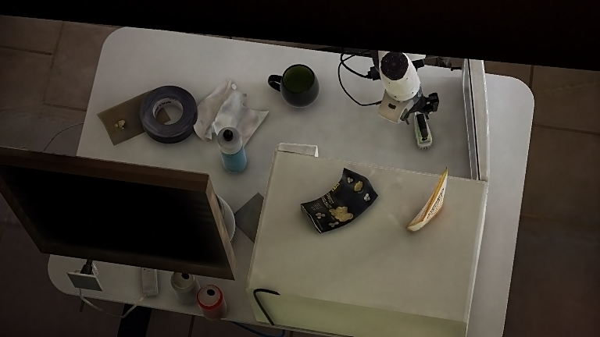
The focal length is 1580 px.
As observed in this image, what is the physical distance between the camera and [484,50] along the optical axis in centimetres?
236.3

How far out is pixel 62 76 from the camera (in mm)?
5217

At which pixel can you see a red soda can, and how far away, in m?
(218, 310), 4.017 m

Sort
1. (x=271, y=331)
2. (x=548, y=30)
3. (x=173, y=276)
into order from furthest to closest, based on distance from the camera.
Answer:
1. (x=271, y=331)
2. (x=173, y=276)
3. (x=548, y=30)

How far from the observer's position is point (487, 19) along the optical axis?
7.761 ft

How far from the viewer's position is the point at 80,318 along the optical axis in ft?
16.089

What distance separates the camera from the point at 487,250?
411.8 centimetres

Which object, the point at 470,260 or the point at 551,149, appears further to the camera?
the point at 551,149

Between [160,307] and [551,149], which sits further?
[551,149]

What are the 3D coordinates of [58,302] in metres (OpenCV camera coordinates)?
(-0.750, 0.417, 4.928)

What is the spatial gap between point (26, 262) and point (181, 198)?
187.7 centimetres

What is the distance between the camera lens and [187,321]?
4880 millimetres

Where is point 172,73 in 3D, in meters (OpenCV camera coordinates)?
(-0.352, -0.262, 4.363)

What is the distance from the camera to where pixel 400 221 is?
3.833m

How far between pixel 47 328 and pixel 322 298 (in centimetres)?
141.3

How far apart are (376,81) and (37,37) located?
1460mm

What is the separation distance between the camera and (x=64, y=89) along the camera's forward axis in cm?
519.9

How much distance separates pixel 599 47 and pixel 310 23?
0.430 m

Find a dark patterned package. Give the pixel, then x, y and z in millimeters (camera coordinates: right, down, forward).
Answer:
(326,207), at (65, 95, 3800)
